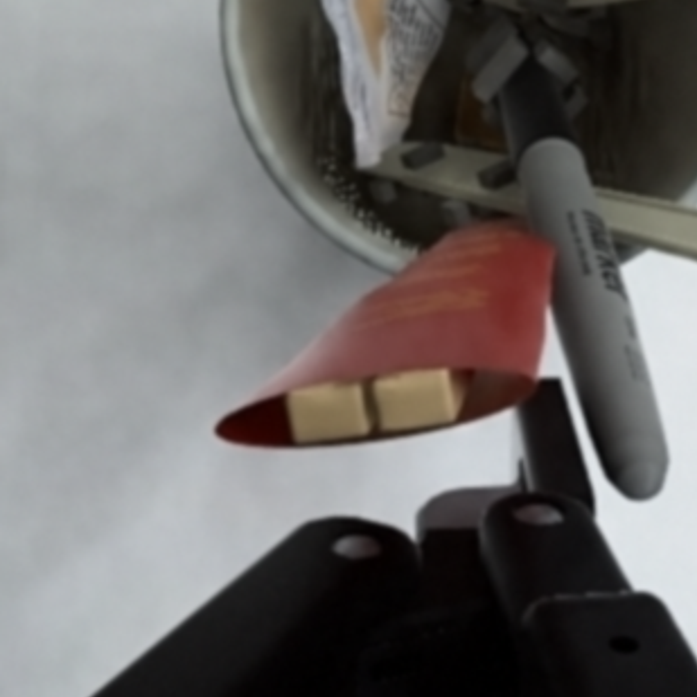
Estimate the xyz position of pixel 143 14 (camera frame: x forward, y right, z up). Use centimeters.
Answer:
(32.5, -5.1, 8.4)

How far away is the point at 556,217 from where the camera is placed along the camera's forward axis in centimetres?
19.4

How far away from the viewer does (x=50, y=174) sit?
32.6 cm

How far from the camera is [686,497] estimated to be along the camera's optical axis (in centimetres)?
32.0

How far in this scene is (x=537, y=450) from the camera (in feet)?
0.474

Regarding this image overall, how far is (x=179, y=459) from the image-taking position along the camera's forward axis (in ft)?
1.065

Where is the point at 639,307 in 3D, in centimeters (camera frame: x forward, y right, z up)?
(32.1, 7.6, 1.0)

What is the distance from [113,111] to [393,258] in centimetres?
14.3

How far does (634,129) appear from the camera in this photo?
0.265m

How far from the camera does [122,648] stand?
325mm

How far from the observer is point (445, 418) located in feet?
0.301
